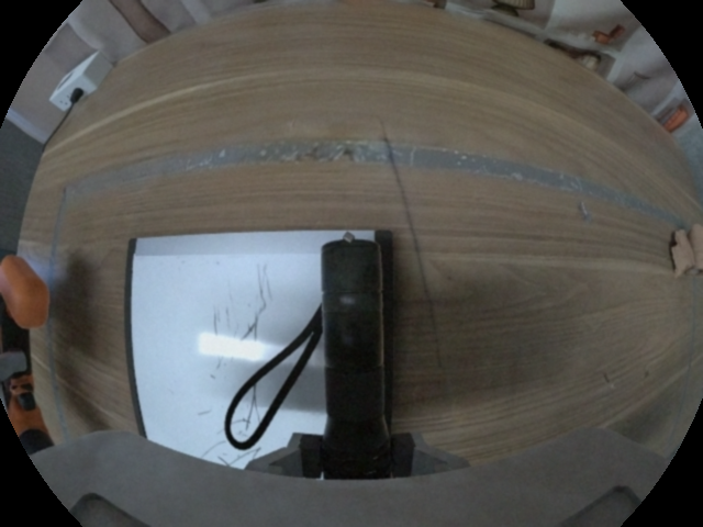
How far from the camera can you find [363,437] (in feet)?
0.283

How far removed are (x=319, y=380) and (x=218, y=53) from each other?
35.0 cm

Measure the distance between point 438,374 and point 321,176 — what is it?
0.161 m

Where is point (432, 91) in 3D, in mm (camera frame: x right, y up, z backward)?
(73, 154, -190)

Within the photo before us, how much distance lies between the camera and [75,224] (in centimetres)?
17.7

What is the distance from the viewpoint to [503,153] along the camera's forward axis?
181mm

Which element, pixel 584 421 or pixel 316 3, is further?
pixel 316 3

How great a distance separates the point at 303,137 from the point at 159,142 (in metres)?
0.153

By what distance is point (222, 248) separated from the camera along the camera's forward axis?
16.0 centimetres

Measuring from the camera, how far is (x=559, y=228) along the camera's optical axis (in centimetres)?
17.2

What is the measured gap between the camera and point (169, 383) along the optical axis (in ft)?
0.481

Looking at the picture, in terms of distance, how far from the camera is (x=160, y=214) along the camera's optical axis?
0.175 meters

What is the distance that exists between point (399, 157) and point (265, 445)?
22.8cm

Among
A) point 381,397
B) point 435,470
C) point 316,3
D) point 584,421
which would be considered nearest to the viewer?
point 435,470

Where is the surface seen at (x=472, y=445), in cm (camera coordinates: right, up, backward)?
(9.3, -13.9, -14.9)

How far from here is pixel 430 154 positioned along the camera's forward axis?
7.09 inches
